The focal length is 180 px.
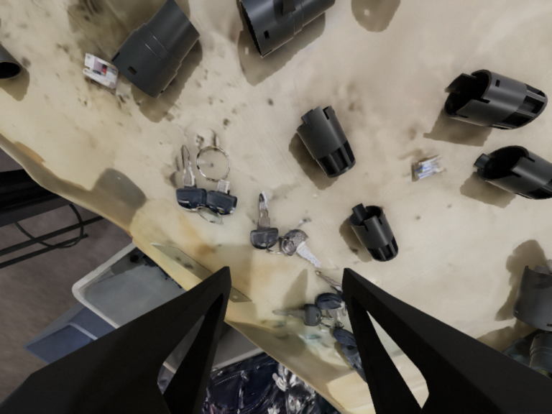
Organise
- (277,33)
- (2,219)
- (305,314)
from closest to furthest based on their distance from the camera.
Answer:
(277,33)
(305,314)
(2,219)

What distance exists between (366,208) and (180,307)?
0.14 metres

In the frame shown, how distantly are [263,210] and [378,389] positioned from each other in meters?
0.11

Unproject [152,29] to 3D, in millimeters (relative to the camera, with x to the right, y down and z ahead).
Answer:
(-63, -90, 93)

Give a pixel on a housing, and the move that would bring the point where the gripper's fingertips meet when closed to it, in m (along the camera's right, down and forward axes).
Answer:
[475, 102], offset (0.102, -0.097, -0.011)

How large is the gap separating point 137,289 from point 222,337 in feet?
0.98

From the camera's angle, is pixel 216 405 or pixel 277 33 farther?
pixel 216 405

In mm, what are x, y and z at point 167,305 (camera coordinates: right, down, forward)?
(-38, 35, 65)

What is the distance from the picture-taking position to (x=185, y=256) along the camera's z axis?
16.9 cm

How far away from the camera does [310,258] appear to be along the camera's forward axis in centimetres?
16.3

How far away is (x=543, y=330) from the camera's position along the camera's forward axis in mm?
178

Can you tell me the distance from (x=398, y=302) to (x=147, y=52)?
0.16m

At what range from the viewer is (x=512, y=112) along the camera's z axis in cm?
10.2

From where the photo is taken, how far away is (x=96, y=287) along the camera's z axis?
48.4 cm

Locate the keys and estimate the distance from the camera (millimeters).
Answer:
[227, 203], 144 millimeters

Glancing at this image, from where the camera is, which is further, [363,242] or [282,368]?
[282,368]

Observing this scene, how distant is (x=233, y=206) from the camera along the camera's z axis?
0.475 ft

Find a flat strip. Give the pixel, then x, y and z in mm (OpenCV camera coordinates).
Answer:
(189, 265), at (-81, 55, 172)

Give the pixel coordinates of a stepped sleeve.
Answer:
(168,29)

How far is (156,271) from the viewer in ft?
2.09

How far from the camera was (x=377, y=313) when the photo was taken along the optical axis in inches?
2.77
